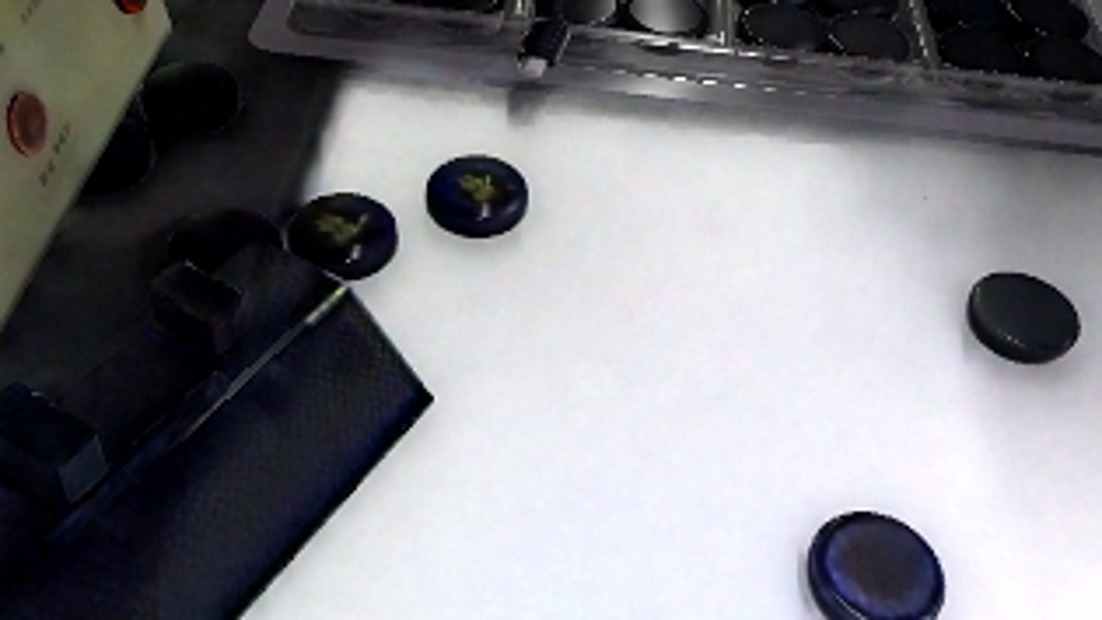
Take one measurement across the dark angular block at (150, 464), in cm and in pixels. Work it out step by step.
Real size ≈ 6.2 cm
Endpoints: (67, 389), (276, 577)
Apparent size = √((276 − 67)² + (577 − 389)²) = 281 px
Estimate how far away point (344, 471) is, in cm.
27.6
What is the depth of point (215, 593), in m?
0.248
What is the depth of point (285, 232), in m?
0.341
